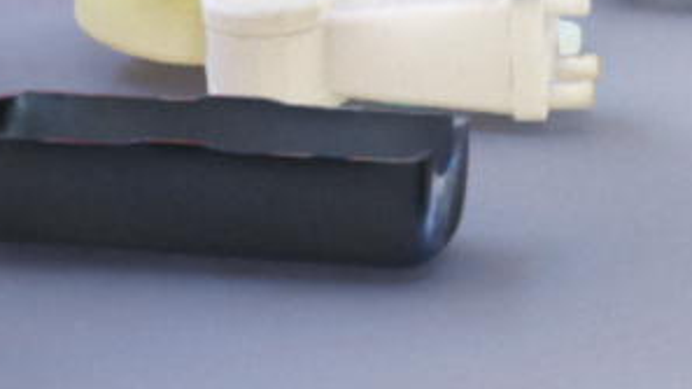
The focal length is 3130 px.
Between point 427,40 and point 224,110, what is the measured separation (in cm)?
10.9

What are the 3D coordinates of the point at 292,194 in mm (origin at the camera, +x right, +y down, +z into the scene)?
(-11, 0, 634)

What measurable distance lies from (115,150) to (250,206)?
0.030 meters

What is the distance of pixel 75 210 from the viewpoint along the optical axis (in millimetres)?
649

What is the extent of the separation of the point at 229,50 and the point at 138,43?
53mm

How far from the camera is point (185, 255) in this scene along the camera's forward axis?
2.146 ft

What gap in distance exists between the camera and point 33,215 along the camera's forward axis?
65.2cm

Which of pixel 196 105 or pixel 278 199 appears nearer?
pixel 278 199

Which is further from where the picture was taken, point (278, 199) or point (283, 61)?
point (283, 61)

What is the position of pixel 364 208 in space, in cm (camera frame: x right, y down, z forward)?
(0.4, 0.3, 63.1)

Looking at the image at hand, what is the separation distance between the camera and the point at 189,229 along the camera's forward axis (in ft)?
2.114

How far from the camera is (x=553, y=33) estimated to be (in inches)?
31.60

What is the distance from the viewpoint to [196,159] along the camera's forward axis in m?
0.638

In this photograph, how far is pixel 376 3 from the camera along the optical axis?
31.02 inches

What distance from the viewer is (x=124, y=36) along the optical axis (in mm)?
834
